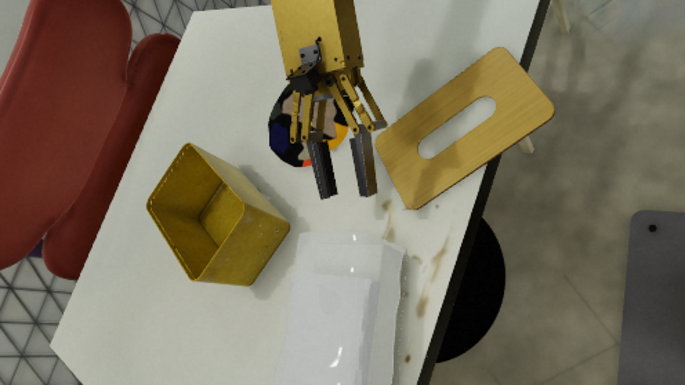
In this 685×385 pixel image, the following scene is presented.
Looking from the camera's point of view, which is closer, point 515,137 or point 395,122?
point 515,137

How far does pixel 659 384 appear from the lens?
2.944ft

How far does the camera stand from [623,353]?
948mm

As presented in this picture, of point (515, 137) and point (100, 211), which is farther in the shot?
point (100, 211)

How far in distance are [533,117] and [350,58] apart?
0.22m

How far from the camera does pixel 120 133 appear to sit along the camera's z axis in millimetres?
1018

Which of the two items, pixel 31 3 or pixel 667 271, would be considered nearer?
pixel 31 3

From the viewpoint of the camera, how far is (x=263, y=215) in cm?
60.6

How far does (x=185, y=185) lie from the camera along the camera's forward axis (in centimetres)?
73.9

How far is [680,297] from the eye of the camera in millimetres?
919

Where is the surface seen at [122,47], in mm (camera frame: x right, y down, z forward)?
(-477, -316, 978)

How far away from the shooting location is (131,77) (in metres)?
1.02

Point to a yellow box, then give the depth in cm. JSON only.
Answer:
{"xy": [245, 222], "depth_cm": 58.5}

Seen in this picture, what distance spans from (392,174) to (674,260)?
2.564 ft

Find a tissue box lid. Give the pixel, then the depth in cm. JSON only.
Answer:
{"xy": [519, 111], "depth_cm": 50.2}

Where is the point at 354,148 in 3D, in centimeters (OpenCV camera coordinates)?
(1.4, -4.9, 49.0)

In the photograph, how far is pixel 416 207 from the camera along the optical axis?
1.780 feet

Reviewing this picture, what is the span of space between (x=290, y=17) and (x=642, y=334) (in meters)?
0.98

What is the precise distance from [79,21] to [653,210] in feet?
4.28
